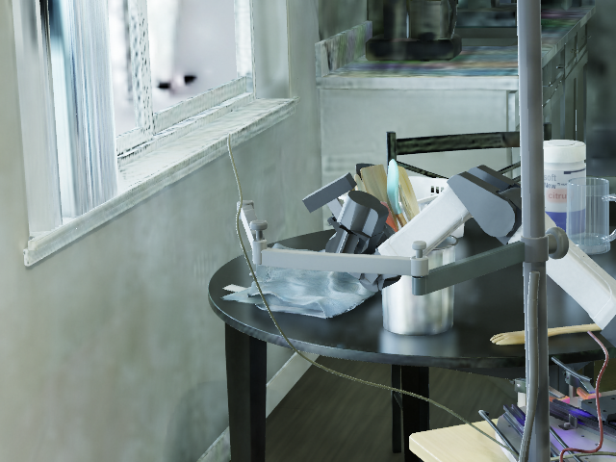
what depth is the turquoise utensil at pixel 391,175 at about 2.79 m
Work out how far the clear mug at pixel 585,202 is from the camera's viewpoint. about 3.23 m
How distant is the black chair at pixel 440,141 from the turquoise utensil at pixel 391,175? about 1.31 m
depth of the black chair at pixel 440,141 about 4.07 m
